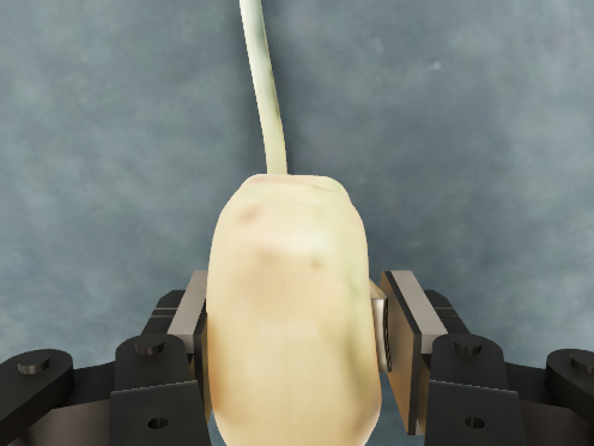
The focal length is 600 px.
What's the range from the camera to point (177,203) (millimeters)? Just the number.
Answer:
194
Let me check the distance from point (90,124) to point (113,267). Give it in millimeters. Just the number.
Answer:
48
Check if point (226,277) is closer to camera than point (565,221). True or false?
Answer:
true
checking depth order, point (220,314) or point (90,124) nearer the camera?
Answer:
point (220,314)
